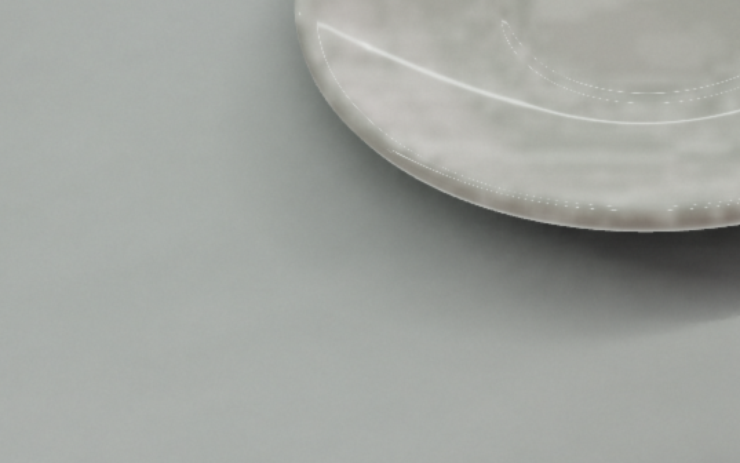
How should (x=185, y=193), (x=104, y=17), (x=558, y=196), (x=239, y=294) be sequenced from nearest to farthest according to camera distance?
(x=558, y=196) < (x=239, y=294) < (x=185, y=193) < (x=104, y=17)

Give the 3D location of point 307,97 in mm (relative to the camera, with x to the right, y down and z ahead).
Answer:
(-13, -29, 293)

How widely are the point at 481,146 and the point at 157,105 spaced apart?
8.4 centimetres

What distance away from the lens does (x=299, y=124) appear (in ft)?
0.946

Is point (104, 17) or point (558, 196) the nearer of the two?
point (558, 196)

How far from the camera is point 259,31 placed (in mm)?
310

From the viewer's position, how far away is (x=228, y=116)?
0.294 metres

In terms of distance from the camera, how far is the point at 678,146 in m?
0.251

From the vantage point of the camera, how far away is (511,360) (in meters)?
0.240

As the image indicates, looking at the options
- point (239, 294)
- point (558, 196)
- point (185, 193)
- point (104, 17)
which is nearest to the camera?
point (558, 196)

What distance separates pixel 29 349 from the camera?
0.263 meters

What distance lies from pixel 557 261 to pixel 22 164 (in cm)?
12.2

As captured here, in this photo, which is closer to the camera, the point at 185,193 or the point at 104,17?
the point at 185,193

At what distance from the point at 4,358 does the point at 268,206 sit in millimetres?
60

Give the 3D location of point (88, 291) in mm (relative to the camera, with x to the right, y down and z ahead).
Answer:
(-56, 12, 270)

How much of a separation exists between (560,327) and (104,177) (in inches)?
4.18

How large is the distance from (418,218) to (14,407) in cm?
8.5

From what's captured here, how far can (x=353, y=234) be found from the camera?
26.6cm

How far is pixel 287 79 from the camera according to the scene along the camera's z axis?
29.8cm

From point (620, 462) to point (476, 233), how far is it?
5.6 cm

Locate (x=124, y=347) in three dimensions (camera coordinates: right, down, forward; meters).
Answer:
(-0.047, 0.022, 0.259)

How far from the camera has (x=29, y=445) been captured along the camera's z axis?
0.249m
